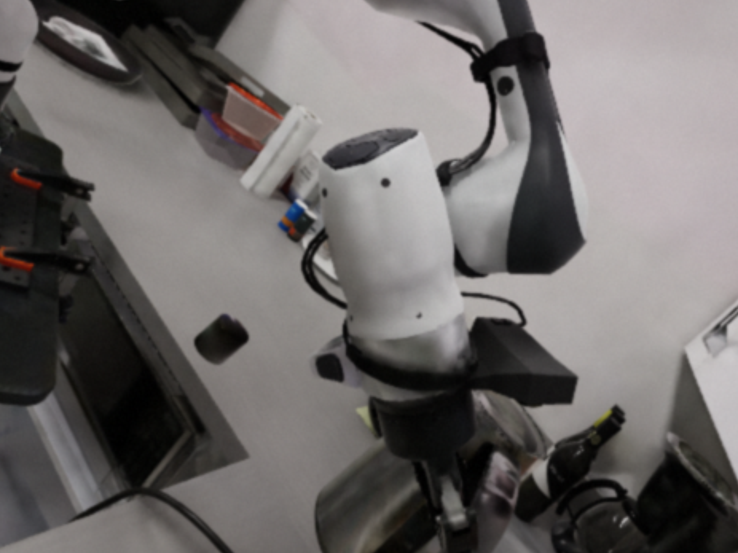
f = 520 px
[request] For the food container seen at 239,156 and the black coffee maker seen at 670,507, how much farther from the camera is the first in meters?
[reply] 0.610
[request] Give me the depth of the glass coffee jug seen at 606,534. (in meters)
[reply] 1.018
[request] Depth to pixel 139,550, please. (in meters)
[reply] 0.565
